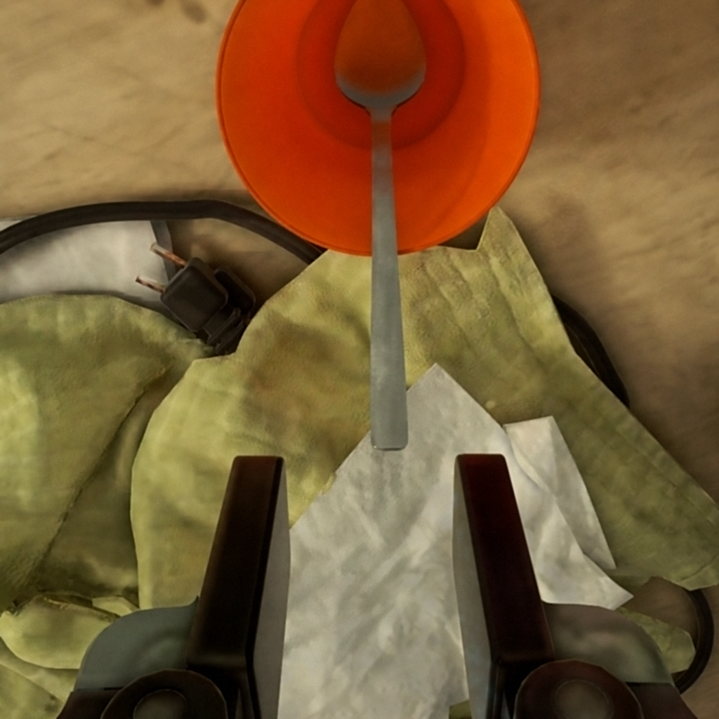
Test item: indicate whether the surface at (113, 178) is located left or right of the gripper. left
What is the Euclidean distance from the gripper fingertips to the black power cord seen at (219, 212)? 18.1 cm
what in-plane offset gets the end effector aligned with the spoon in the wrist cam view 0.5 cm to the right and 2.7 cm up
wrist camera vertical offset from the gripper's centerline to the surface at (105, 3) 4.2 cm up
How far forward of the tool tip is the spoon, along the tool axis? 16.5 cm
For alignment with the surface at (105, 3), would you move the gripper left or right? left
